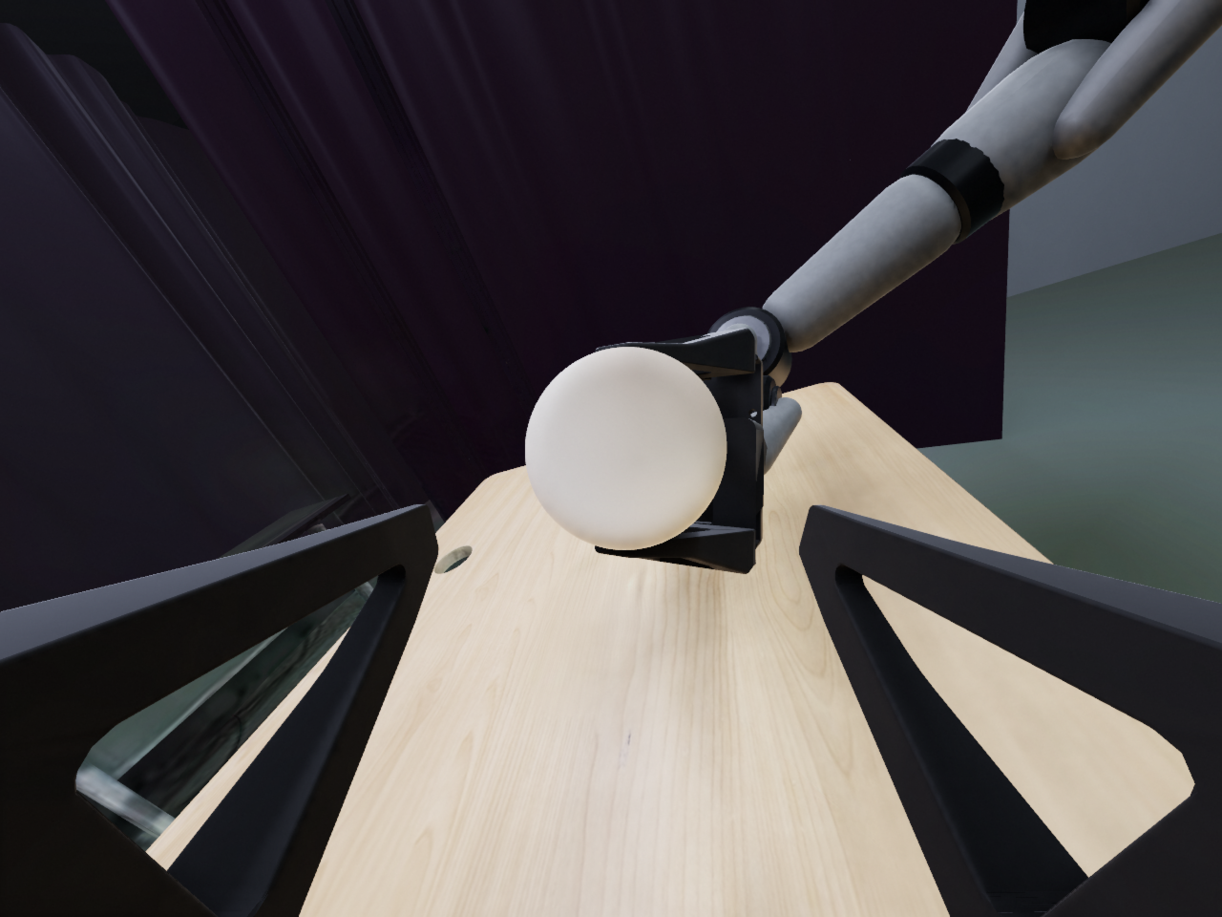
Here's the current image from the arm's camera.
- Check whether the width of the white rounded disc is under 5 inches. (yes/no)
- Yes.
